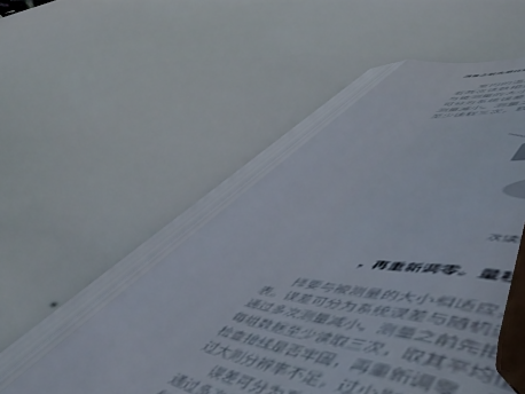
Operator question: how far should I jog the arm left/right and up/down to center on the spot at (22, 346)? left: 5.5cm, down: 4.8cm
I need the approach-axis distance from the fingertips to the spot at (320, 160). 13.1cm
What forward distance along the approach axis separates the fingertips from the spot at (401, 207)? 8.5cm
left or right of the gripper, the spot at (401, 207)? right
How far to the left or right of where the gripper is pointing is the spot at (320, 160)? right: 3.8cm
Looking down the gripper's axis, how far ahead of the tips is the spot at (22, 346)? 6.7cm
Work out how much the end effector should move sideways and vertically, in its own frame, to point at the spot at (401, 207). right: 5.3cm, down: 1.3cm
